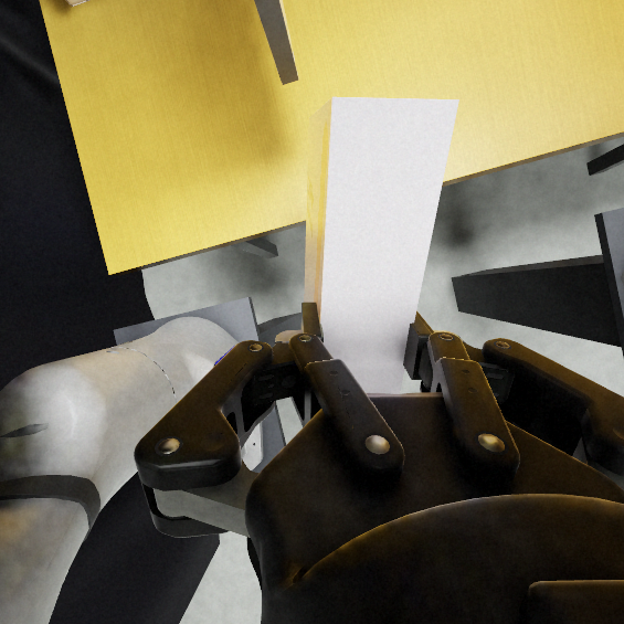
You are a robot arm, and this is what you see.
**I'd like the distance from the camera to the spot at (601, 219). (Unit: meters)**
0.381m

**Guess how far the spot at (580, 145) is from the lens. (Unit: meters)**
0.391m

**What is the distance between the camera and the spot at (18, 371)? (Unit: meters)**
0.693m

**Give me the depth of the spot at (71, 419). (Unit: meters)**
0.207m

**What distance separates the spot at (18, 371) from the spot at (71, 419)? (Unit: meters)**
0.683m

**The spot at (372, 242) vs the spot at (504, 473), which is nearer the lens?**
the spot at (504, 473)

